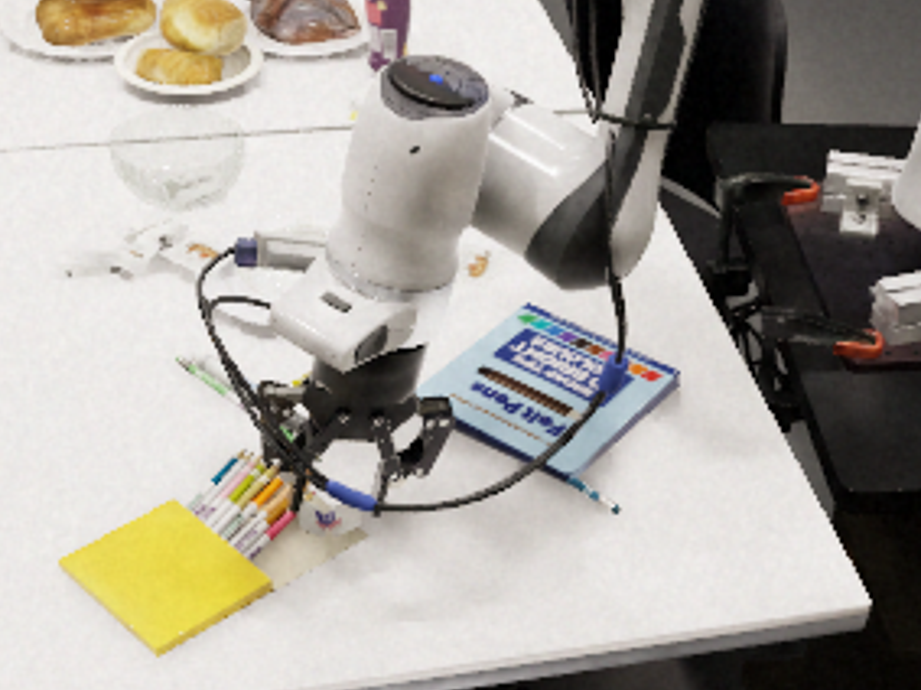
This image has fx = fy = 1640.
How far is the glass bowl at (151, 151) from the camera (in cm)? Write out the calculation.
True span ≈ 12.1 cm
Edges: (111, 159), (247, 159)
Span in the image = 247 - 111 = 136 px
Distance = focal length * true span / span in the image = 1640 * 12.1 / 136 = 145.9 cm
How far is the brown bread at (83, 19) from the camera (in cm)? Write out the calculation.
True span ≈ 12.2 cm
Edges: (36, 18), (154, 22)
Span in the image = sqrt((154 - 36)^2 + (22 - 18)^2) = 118 px
Distance = focal length * true span / span in the image = 1640 * 12.2 / 118 = 169.6 cm
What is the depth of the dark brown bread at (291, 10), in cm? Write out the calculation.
True span ≈ 11.2 cm
Edges: (251, 17), (347, 1)
Span in the image = sqrt((347 - 251)^2 + (17 - 1)^2) = 97 px
Distance = focal length * true span / span in the image = 1640 * 11.2 / 97 = 189.4 cm
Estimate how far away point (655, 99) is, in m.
1.055
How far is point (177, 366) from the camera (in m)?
1.363
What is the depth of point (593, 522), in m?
1.257
